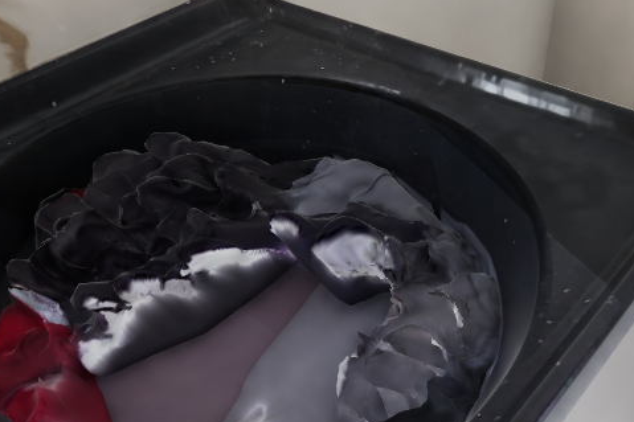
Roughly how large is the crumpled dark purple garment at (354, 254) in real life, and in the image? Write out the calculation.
True size: about 12.4 cm
Edge pixels: (268, 229), (416, 272)
Apparent size = sqrt((416 - 268)^2 + (272 - 229)^2) = 154 px
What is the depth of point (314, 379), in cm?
49.4
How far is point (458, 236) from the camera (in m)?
0.600
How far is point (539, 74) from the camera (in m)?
1.544
